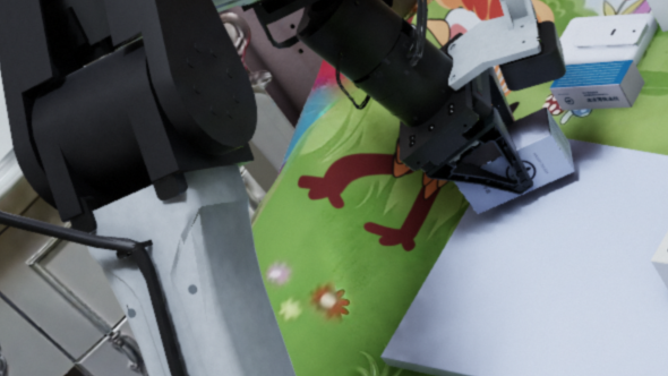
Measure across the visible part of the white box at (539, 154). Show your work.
Physical size ≈ 5.2 cm
Opposite edges: (523, 117), (551, 181)
Size in the image = √((551 - 523)² + (181 - 117)²) = 70 px
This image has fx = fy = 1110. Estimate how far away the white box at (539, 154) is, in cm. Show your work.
Depth = focal length · physical size / size in the image = 1110 · 5.2 / 70 = 82.5 cm
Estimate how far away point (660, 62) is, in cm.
89.6
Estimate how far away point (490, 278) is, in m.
0.793
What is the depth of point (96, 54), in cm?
52.8
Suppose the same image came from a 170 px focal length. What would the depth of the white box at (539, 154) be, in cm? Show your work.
Depth = focal length · physical size / size in the image = 170 · 5.2 / 70 = 12.6 cm
